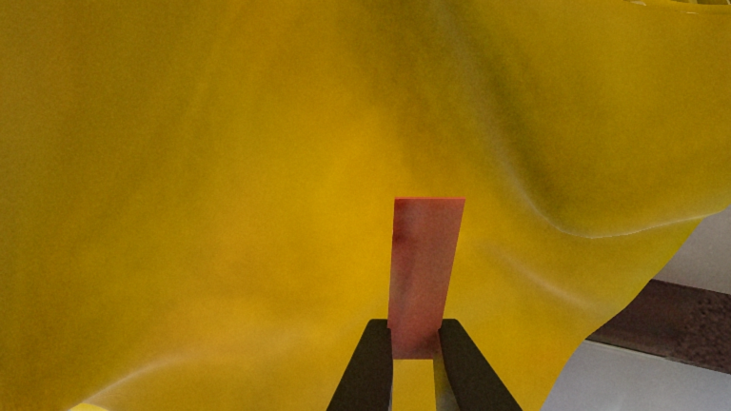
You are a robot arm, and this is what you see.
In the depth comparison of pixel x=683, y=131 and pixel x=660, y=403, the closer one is pixel x=683, y=131.
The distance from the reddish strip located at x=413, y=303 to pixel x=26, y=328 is 8.9 cm.
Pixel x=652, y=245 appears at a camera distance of 16.7 cm.
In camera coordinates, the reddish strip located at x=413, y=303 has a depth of 10.5 cm.
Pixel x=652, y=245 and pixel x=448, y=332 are 8.6 cm apart.
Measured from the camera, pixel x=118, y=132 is 13.2 cm away.
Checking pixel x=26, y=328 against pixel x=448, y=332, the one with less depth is pixel x=448, y=332.
